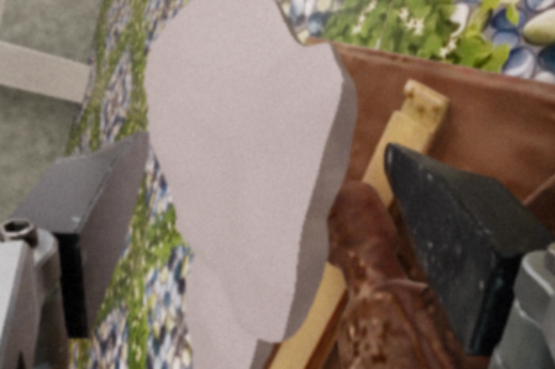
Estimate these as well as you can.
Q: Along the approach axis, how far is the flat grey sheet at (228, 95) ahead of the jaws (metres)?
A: 0.026m.
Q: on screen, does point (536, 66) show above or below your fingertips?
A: Above.
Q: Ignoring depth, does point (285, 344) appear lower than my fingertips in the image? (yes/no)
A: Yes.
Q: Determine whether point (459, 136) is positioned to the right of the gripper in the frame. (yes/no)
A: Yes.
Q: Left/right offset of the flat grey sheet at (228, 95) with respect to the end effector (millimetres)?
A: 11mm left.
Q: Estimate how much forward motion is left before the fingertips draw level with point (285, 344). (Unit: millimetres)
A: 45mm.
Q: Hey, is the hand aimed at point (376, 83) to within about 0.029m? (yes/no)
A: No.
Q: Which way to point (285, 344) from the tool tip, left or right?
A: Right.
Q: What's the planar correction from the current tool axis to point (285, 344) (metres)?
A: 0.012m right / 0.114m down.
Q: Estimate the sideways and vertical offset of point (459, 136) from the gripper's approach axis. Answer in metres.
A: 0.067m right / 0.012m down.
